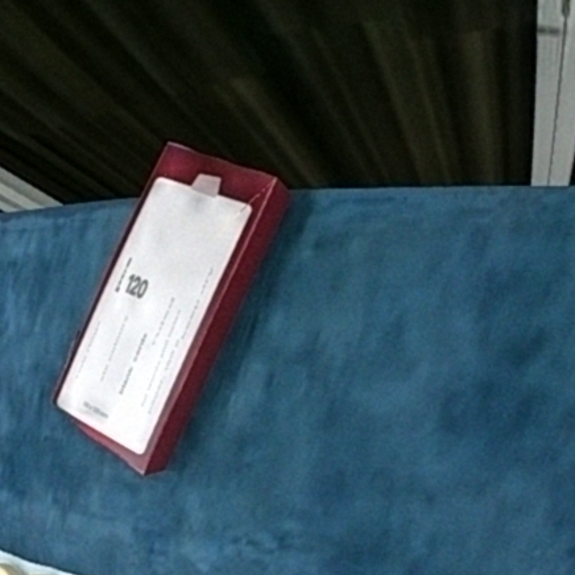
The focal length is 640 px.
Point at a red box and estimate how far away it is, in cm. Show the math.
Position in the image: (151, 372)
Edge pixels: (101, 442), (230, 163)
Size in the image = √((230 - 101)² + (442 - 163)²) = 307 px
Real size ≈ 13.2 cm
Depth = focal length × real size / size in the image = 640 × 13.2 / 307 = 27.5 cm
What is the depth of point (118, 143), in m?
0.42
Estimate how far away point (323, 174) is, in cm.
50.4
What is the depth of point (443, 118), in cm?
44.4
